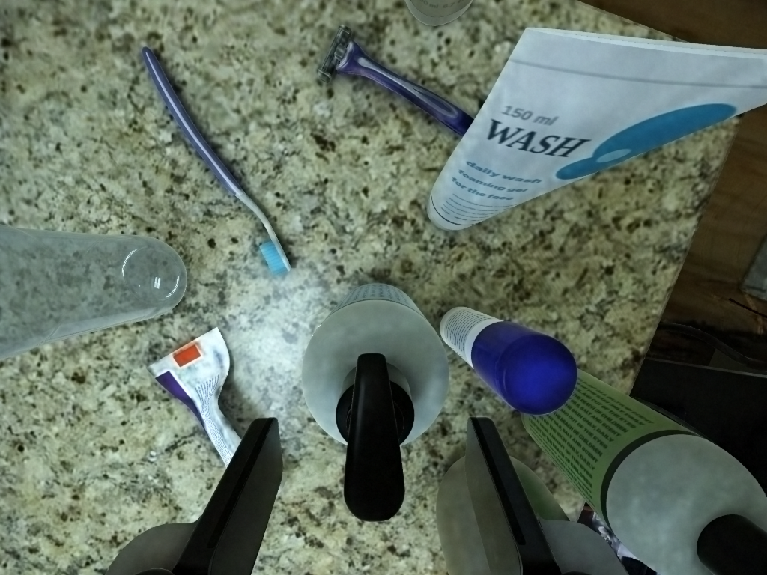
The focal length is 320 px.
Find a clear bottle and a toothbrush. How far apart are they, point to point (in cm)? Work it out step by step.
Clear bottle: pixel (103, 294), depth: about 17.0 cm
Toothbrush: pixel (276, 264), depth: about 23.7 cm
Gap in the image plane: about 7.1 cm
Depth gap = 23.7 - 17.0 = 6.7 cm
Total distance = sqrt(gap in the image plane^2 + depth gap^2) = sqrt(7.1^2 + 6.7^2) = 9.8 cm
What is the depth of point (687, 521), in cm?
13.6
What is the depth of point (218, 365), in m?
0.250
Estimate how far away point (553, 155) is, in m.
0.094
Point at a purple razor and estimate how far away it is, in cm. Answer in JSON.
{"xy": [444, 109], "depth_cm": 22.8}
